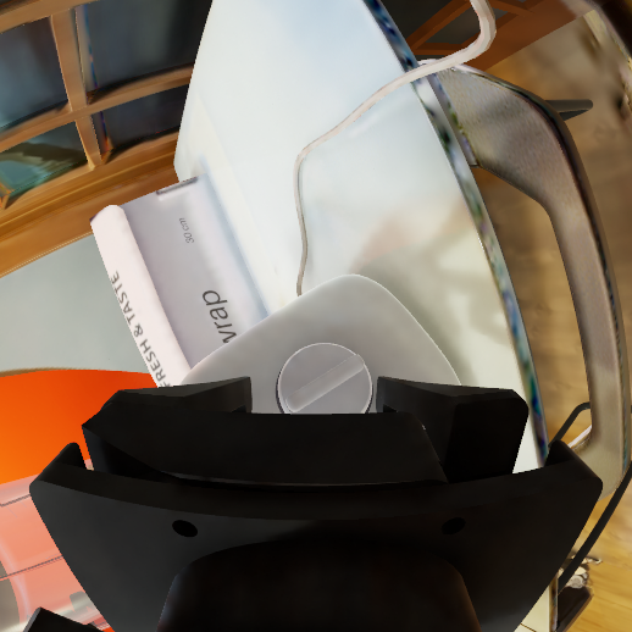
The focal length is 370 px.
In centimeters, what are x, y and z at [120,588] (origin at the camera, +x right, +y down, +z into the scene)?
(-3.9, 5.6, 5.4)

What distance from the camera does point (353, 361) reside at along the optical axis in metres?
0.159

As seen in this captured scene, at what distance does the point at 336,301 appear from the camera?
19.8 cm

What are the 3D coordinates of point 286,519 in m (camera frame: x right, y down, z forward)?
(-0.004, 0.028, 0.047)

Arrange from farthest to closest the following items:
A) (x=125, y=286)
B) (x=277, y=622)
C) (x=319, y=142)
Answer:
1. (x=125, y=286)
2. (x=319, y=142)
3. (x=277, y=622)

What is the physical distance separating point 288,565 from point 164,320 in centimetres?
36.5

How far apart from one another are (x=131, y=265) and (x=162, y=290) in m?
0.049

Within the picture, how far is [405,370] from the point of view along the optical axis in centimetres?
17.8

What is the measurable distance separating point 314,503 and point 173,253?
0.401m

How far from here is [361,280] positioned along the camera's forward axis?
0.211m

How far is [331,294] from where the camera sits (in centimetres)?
20.3

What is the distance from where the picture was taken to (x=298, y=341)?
0.184 metres

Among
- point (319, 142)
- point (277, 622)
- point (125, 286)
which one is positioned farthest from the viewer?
point (125, 286)

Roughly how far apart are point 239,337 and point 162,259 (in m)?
0.249

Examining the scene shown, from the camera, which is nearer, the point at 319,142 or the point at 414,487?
the point at 414,487

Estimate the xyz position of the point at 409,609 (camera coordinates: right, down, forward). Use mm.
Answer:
(12, 38, 37)

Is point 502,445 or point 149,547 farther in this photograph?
point 502,445

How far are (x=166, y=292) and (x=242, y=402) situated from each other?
0.306 metres

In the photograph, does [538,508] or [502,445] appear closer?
[538,508]

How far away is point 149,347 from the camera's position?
1.240 ft

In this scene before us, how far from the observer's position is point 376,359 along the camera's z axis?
0.587 ft

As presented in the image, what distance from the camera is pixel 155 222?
0.395 m

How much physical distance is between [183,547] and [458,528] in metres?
0.043
